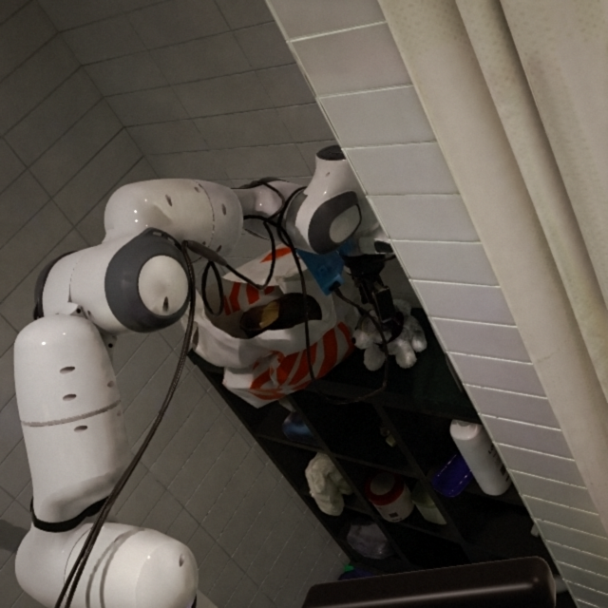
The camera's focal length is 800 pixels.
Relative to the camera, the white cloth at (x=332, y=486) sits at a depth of 1.89 m.
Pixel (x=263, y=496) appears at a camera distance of 2.06 m.
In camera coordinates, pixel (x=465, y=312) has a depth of 1.08 m.
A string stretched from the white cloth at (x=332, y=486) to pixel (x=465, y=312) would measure 0.93 m.
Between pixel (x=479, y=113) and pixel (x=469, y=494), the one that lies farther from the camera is pixel (x=469, y=494).
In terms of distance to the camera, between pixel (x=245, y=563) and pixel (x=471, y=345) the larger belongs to pixel (x=245, y=563).
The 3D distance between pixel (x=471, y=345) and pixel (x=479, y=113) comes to 0.41 m.
